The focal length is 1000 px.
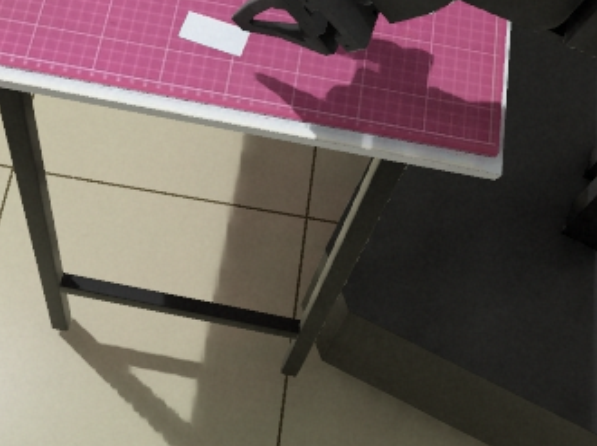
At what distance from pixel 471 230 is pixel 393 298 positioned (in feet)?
0.480

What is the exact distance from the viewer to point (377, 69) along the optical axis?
2.517 feet

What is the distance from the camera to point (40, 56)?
2.392ft

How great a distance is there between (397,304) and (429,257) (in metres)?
0.080

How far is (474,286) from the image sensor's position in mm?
1272

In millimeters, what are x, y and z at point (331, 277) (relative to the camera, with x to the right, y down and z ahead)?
(36, 60, 1105)

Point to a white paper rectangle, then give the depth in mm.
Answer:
[236,37], 760 mm

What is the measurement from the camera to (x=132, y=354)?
1432mm

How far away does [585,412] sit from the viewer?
1.223 m

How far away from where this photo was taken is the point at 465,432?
140.3 cm

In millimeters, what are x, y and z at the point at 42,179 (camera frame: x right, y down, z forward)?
(-266, -45, 1018)

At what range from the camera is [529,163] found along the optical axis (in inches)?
53.57

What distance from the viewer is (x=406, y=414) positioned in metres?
1.456

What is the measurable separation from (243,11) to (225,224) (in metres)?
0.864

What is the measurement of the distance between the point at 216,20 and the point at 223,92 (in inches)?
2.54
